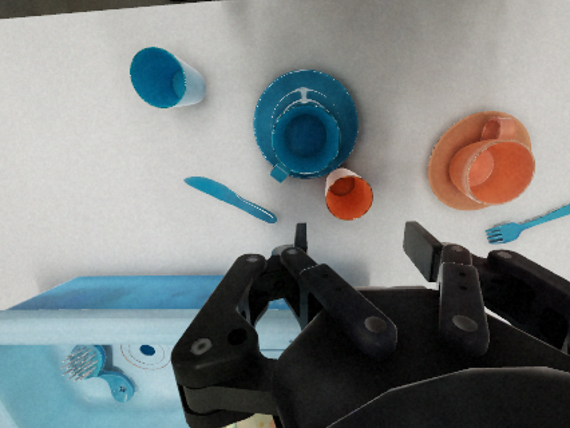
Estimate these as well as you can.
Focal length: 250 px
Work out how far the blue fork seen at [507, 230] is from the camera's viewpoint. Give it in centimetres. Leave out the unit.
25.2
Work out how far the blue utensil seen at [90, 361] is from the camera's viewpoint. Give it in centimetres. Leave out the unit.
30.3
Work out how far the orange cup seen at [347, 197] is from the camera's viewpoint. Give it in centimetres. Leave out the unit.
25.5
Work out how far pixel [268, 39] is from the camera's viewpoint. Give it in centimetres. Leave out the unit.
21.4
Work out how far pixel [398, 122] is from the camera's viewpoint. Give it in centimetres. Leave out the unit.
22.9
